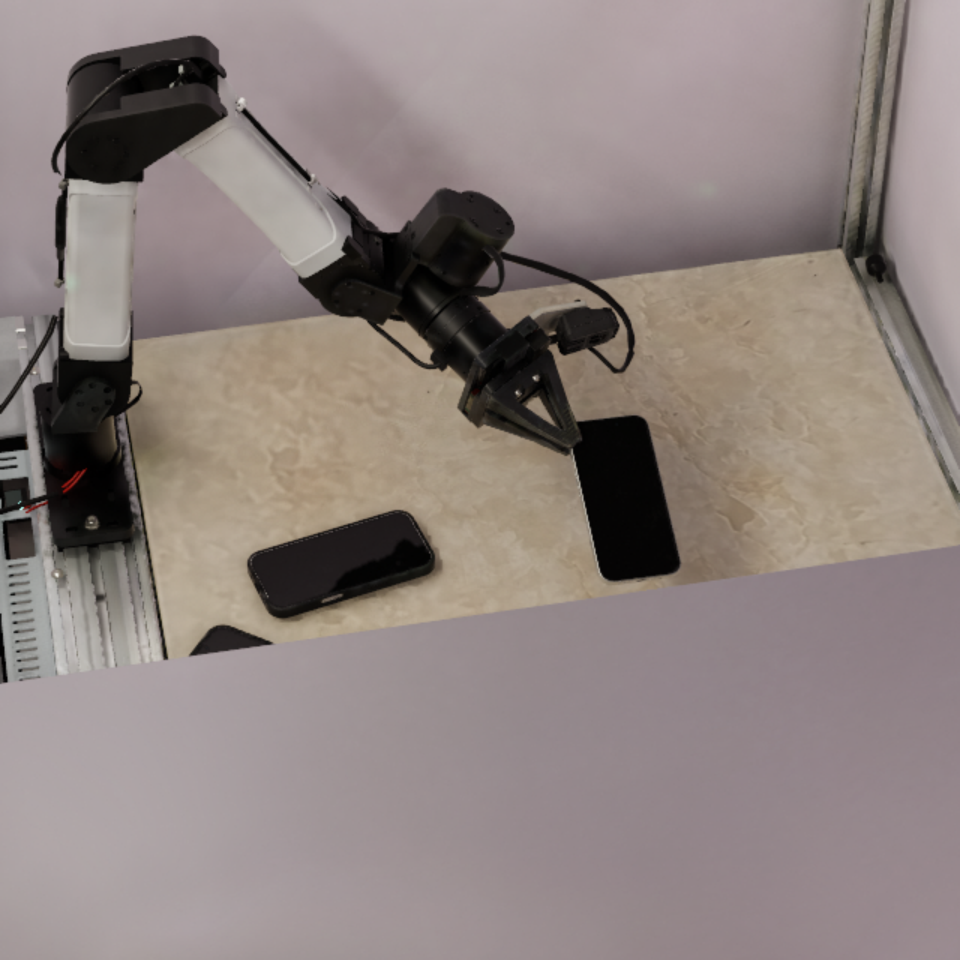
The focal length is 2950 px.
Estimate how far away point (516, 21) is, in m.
2.64
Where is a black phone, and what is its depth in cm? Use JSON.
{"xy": [629, 491], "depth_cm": 245.2}
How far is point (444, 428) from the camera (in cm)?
265.5
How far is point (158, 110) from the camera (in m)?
2.29
